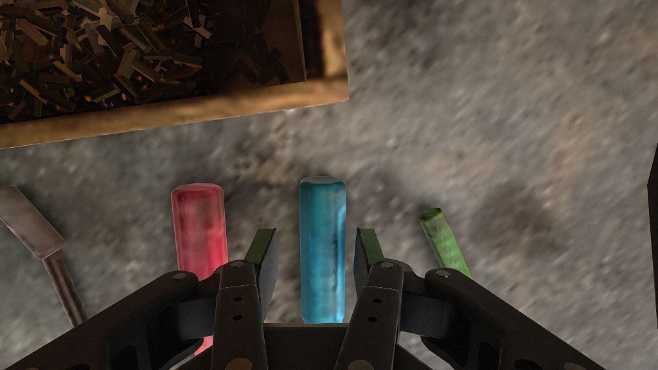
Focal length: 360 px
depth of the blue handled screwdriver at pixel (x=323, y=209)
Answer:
about 16.5 centimeters
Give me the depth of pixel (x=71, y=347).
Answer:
about 8.8 centimeters
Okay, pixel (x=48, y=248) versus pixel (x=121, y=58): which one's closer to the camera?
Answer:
pixel (x=121, y=58)
